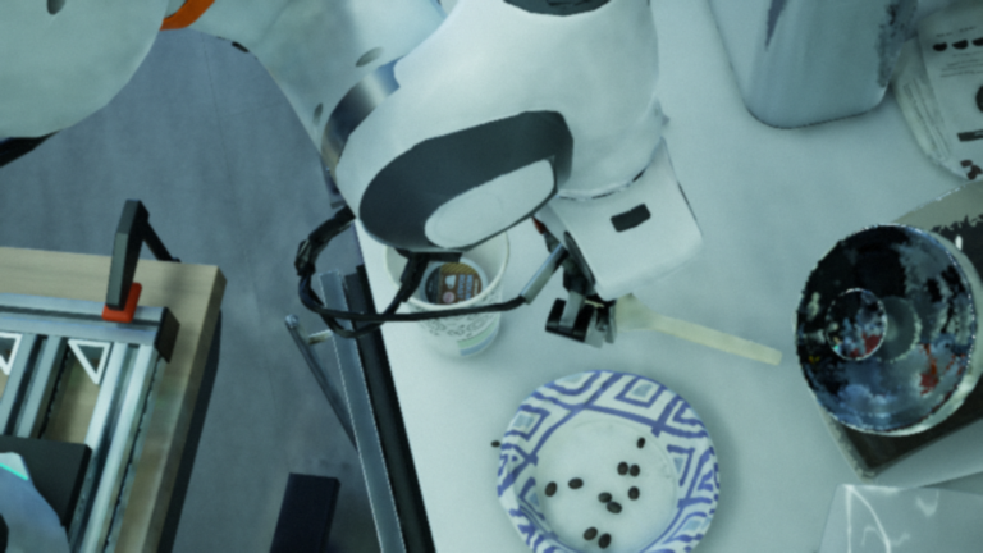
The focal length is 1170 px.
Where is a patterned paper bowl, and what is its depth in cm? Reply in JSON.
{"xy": [675, 460], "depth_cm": 83.7}
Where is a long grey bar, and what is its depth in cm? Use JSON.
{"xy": [393, 521], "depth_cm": 89.3}
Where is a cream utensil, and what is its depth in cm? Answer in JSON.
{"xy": [625, 321], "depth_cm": 83.5}
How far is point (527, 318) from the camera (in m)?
0.90
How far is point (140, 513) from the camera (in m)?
0.96
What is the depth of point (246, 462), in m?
1.78
